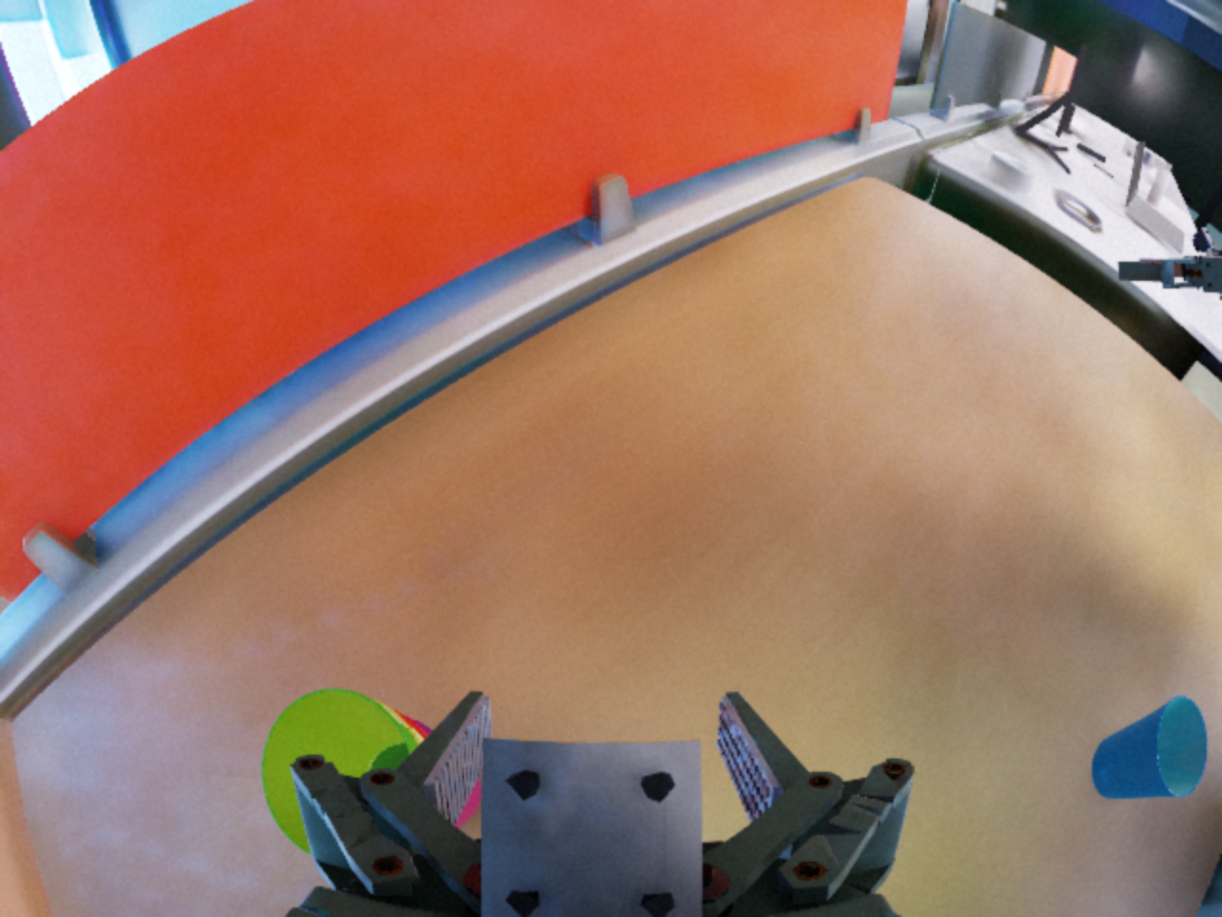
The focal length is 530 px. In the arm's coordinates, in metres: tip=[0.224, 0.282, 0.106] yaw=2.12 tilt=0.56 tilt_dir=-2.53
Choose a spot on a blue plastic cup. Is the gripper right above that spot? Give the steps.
Blue plastic cup: pixel (1112, 768)
Spot straight below the gripper: (615, 745)
Gap right in the picture ≈ 0.374 m
Gap up in the picture ≈ -0.090 m
Picture right, in the arm's axes = (cos(yaw), sin(yaw)) = (cos(2.12), sin(2.12)) = (-0.522, 0.853)
Picture up, in the arm's axes = (-sin(yaw), cos(yaw)) = (-0.853, -0.522)
Move = gap right * picture right + gap up * picture up = 0.374 * (-0.522, 0.853) + (-0.090) * (-0.853, -0.522) = (-0.118, 0.366) m
Target = tip + move = (0.224, 0.282) + (-0.118, 0.366) = (0.106, 0.648) m
Length of the move = sqrt((-0.118)^2 + 0.366^2) = 0.385 m
Lined up (within 0.02 m)? 0.385 >= 0.02, so no
